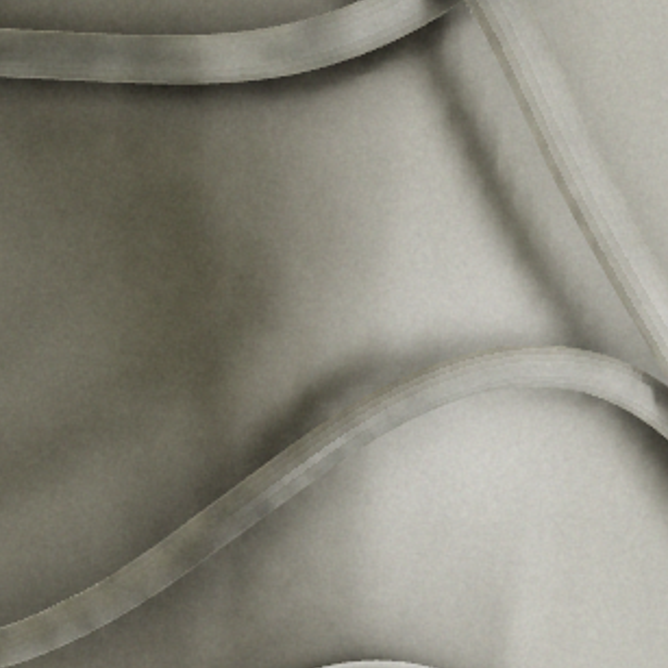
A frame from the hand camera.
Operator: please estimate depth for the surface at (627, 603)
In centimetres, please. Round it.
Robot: 12 centimetres.
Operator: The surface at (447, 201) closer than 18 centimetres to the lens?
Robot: Yep.
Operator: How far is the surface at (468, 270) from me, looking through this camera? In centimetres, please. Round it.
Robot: 13 centimetres.
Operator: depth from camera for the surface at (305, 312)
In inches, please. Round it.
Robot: 5 inches.
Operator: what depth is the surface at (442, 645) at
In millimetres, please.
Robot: 119 millimetres.
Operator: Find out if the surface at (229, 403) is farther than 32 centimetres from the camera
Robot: Nope.
